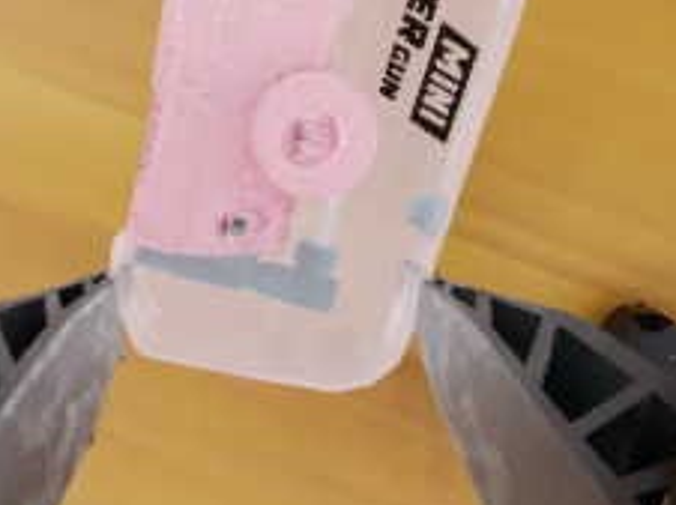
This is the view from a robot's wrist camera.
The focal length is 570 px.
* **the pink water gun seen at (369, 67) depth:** 94 mm
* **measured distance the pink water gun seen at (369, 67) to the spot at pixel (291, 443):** 190 mm
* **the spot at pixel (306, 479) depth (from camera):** 250 mm
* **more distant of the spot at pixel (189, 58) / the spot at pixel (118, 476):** the spot at pixel (118, 476)
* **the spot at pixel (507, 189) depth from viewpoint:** 224 mm
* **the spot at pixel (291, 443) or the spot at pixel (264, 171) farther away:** the spot at pixel (291, 443)
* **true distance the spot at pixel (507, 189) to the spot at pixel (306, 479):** 145 mm
